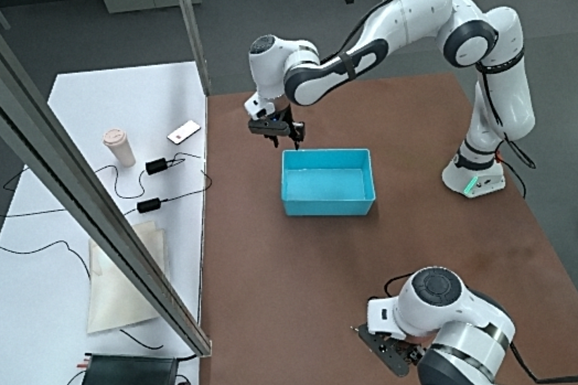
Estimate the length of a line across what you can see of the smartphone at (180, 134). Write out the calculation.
True size: about 13.7 cm
Edges: (172, 141), (196, 123)
Apparent size = sqrt((196 - 172)^2 + (141 - 123)^2) = 30 px
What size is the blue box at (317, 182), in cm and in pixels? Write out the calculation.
True size: about 32.8 cm
Edges: (282, 182), (372, 182)
Apparent size = 372 - 282 = 90 px
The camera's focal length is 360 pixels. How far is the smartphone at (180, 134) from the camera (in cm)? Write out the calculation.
Depth = focal length * true size / apparent size = 360 * 13.7 / 30 = 164.4 cm
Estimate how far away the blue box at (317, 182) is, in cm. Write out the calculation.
Depth = focal length * true size / apparent size = 360 * 32.8 / 90 = 131.2 cm
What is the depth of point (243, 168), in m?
1.474
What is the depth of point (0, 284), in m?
1.247
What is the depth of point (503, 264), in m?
1.205
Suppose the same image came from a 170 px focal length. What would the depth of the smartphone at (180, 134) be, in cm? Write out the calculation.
Depth = focal length * true size / apparent size = 170 * 13.7 / 30 = 77.6 cm
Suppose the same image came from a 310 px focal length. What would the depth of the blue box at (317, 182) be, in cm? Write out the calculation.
Depth = focal length * true size / apparent size = 310 * 32.8 / 90 = 113.0 cm
